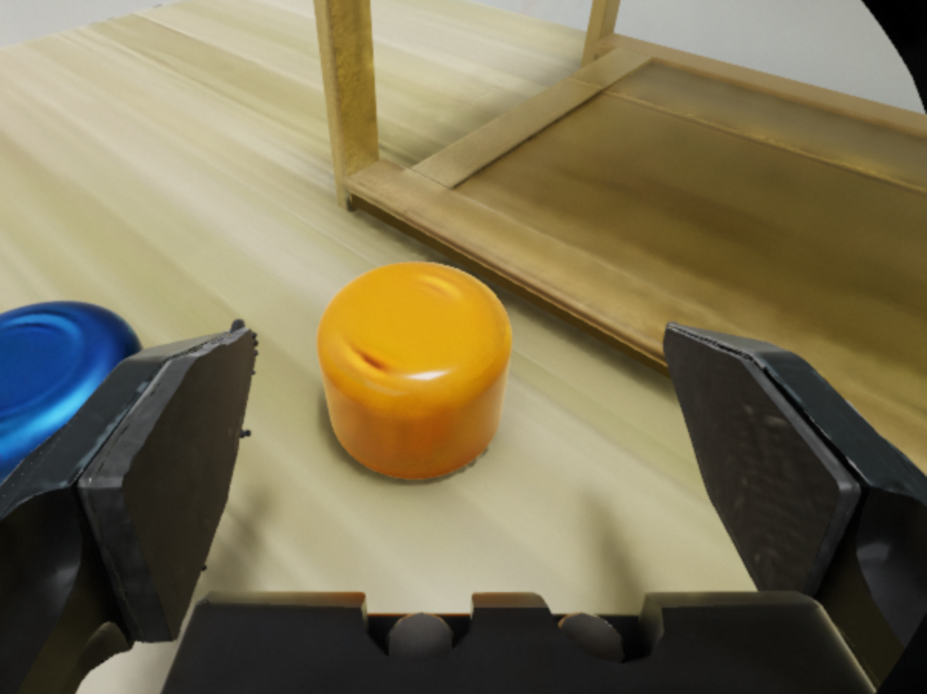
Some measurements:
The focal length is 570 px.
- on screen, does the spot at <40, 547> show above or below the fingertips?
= below
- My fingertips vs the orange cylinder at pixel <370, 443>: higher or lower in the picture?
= higher
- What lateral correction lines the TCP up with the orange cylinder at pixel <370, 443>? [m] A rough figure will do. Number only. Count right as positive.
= -0.02
